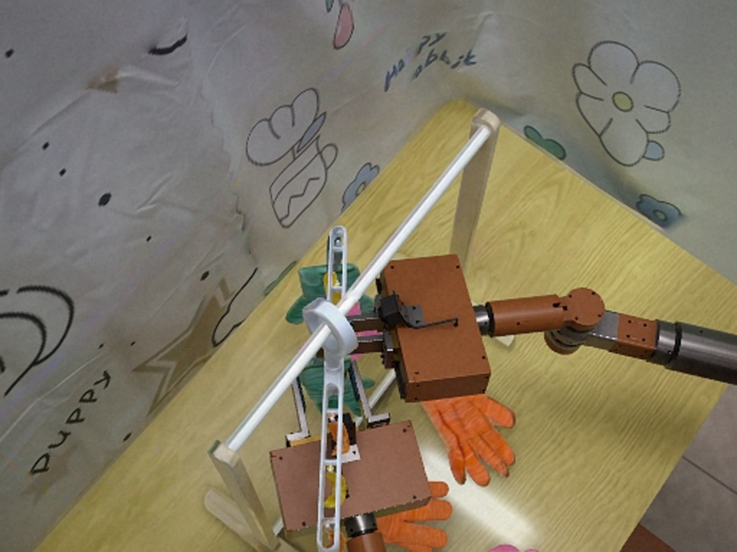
The orange glove located at (457, 437) — depth?
About 1.251 meters.
Find the distance between the clothes rack located at (472, 168) and the camera.
About 1.011 meters.
Which is the closer of the two, point (233, 526) or the white plastic hanger located at (341, 348)?
The white plastic hanger located at (341, 348).
camera to point (683, 463) distance pls
About 2.015 meters.
Does the camera see point (320, 269) from a shorter distance than point (398, 258)? Yes or no?
Yes.
Would you say point (677, 522) or point (592, 302) is farther from the camera?
Point (677, 522).
